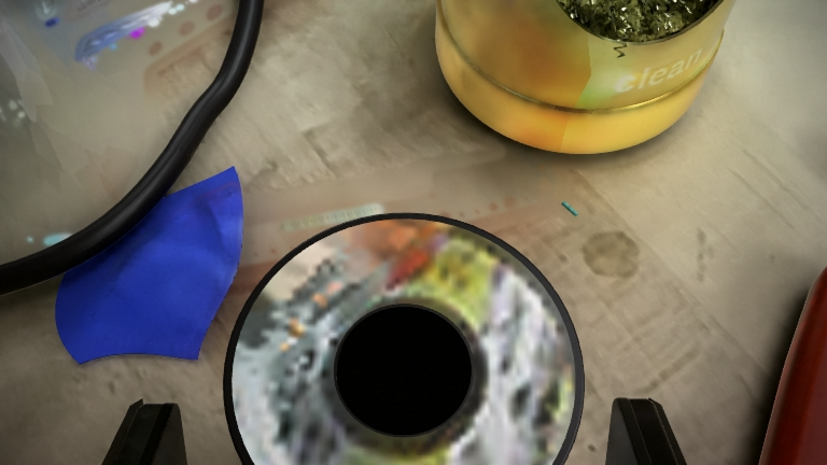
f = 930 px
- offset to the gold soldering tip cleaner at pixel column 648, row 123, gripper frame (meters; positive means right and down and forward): +0.056, -0.029, +0.068
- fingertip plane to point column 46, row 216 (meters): 0.060
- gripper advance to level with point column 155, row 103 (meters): 0.085
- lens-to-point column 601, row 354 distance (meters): 0.194
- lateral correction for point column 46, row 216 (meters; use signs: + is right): -0.080
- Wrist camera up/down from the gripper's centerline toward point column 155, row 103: up
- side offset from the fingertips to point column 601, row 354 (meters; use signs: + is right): +0.042
